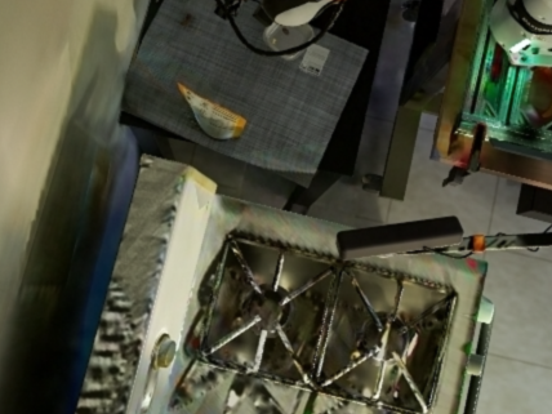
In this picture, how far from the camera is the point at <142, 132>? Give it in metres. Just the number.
1.68
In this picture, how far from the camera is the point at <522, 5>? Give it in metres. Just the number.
1.49
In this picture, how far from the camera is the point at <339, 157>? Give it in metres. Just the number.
1.62
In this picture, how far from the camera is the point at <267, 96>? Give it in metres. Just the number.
1.62
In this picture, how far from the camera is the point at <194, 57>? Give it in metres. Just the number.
1.62
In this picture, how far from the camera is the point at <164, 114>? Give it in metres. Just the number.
1.59
